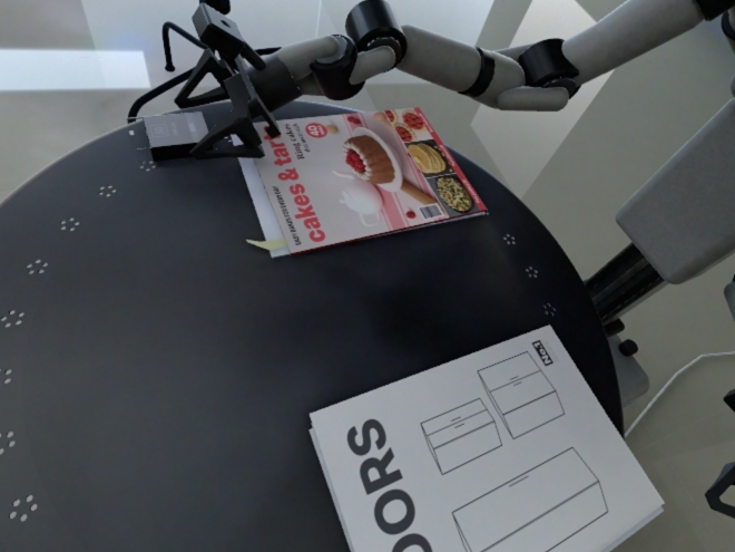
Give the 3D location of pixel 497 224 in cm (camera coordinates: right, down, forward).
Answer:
(18.0, -7.2, 60.3)

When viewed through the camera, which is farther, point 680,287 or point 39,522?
point 680,287

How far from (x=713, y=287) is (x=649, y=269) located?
108.1cm

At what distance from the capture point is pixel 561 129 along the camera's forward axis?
2.022m

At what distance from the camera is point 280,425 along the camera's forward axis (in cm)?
41.4

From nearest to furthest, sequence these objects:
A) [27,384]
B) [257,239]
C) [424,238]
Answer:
[27,384] → [257,239] → [424,238]

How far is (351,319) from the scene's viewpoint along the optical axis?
483 millimetres

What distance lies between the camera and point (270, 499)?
383 mm

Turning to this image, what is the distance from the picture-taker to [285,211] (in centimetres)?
53.2

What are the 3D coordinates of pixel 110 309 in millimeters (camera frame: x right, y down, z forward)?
(-241, 30, 438)

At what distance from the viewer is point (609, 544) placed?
414 mm

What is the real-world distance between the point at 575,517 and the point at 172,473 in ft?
1.175

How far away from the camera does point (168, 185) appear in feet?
1.724

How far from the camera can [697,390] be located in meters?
1.406

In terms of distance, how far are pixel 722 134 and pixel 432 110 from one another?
1.391 m

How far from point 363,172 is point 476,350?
0.893ft

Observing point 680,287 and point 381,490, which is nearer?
point 381,490
